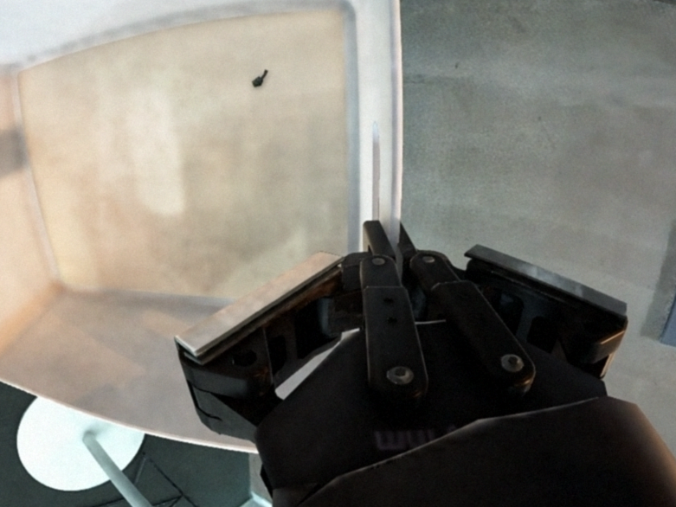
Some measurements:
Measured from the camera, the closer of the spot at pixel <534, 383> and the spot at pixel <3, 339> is the spot at pixel <534, 383>.
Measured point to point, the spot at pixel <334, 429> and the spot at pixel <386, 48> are 11.9 cm apart.
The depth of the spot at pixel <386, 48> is 11.9 cm.
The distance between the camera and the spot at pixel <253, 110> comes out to 26.9 cm.
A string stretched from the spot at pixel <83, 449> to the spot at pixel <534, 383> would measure 164.8 cm.
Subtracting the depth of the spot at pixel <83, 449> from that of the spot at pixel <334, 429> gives -104.0 cm.
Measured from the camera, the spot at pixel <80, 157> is 29.1 cm away.
